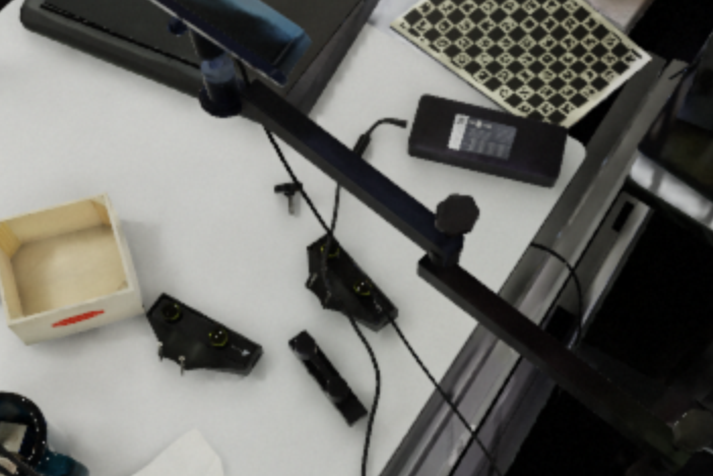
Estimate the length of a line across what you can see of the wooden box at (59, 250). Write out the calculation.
Real span: about 14.7 cm
Endpoints: (48, 205), (79, 331)
Span in the image = sqrt((79 - 48)^2 + (331 - 205)^2) = 130 px
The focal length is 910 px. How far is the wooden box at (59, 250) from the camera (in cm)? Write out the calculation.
Distance = focal length * real span / span in the image = 910 * 14.7 / 130 = 102.9 cm
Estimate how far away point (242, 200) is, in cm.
113.3
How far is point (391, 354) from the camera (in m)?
1.075
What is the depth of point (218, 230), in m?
1.112
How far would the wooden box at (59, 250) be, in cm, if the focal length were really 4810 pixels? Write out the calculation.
Distance = focal length * real span / span in the image = 4810 * 14.7 / 130 = 543.9 cm
